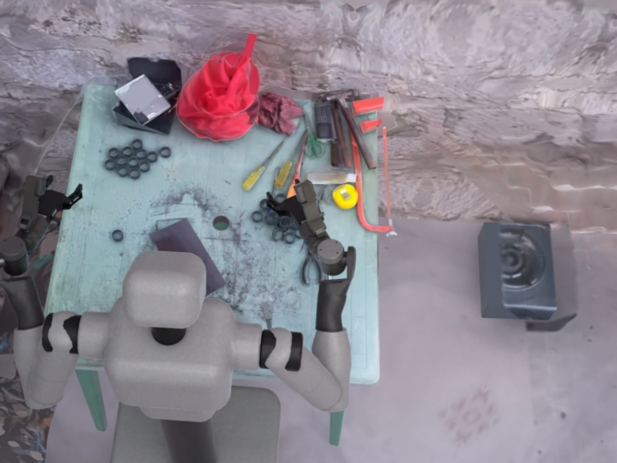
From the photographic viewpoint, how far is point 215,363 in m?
2.071

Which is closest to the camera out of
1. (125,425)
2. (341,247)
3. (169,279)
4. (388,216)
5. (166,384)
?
(169,279)

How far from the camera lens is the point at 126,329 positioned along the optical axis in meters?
2.093

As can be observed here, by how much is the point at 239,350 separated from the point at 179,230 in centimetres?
69.2

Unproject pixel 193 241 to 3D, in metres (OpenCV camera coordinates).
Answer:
(-0.307, 0.028, 2.710)

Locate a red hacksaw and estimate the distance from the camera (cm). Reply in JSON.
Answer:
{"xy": [356, 157], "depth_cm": 284.7}

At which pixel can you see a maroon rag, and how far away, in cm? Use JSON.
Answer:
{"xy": [288, 115], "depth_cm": 287.4}

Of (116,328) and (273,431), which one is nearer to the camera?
(116,328)

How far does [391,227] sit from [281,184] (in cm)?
32.2

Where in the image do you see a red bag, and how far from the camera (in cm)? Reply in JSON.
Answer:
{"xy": [234, 105], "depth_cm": 267.7}

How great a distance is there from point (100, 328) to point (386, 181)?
40.21 inches

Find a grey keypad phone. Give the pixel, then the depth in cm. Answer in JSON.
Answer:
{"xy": [327, 135], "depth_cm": 287.4}

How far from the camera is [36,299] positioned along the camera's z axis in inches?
92.67

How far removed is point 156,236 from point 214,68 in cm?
46.9

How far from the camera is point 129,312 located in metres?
1.938

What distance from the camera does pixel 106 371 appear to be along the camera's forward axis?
81.97 inches

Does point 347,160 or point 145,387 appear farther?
point 347,160

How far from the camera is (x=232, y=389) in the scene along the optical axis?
3028 millimetres

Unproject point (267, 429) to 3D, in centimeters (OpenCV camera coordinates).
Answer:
(-12.0, 58.0, 297.6)

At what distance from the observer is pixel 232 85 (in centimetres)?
265.7

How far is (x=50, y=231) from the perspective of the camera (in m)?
2.483
